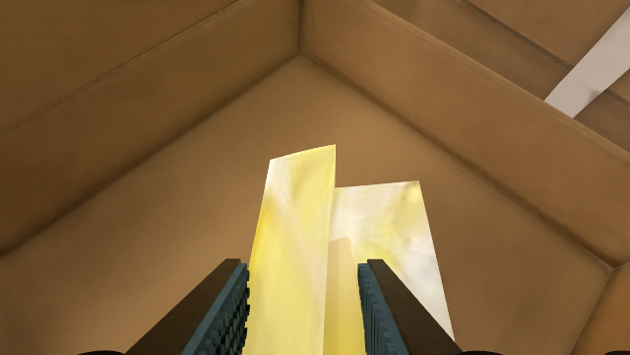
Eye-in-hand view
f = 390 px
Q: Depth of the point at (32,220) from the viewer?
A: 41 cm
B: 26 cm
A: B
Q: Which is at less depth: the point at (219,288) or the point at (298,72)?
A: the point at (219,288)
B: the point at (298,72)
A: A
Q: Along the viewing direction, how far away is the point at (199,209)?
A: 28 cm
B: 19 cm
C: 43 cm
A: A
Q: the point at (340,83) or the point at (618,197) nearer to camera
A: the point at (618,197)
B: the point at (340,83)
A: A
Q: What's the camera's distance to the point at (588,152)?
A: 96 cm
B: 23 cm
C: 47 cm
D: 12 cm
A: B
